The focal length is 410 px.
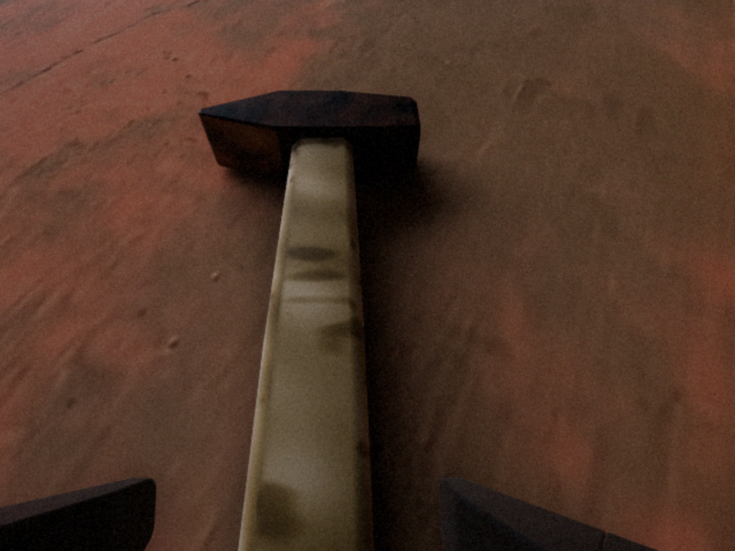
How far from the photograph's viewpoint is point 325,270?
99 mm

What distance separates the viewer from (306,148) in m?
0.13

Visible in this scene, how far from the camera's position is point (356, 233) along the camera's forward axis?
0.361 feet

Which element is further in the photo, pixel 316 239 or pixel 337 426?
pixel 316 239

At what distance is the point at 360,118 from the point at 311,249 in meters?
0.05

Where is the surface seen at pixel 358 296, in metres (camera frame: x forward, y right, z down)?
(0.098, -0.002, 0.005)

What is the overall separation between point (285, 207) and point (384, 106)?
0.166 ft

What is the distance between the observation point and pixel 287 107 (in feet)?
0.43

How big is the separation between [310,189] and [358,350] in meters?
0.05

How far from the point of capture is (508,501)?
5.8cm

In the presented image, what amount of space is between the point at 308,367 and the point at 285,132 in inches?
3.06

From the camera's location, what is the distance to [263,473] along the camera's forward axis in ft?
0.24

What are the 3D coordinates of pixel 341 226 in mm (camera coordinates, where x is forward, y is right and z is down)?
(108, -7, -13)

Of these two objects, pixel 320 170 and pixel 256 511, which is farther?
pixel 320 170

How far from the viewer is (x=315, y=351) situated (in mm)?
87

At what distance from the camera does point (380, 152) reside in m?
0.14

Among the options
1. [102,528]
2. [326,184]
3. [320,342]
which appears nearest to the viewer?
[102,528]

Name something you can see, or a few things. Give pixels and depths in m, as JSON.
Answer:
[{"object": "hammer", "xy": [311, 286], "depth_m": 0.097}]
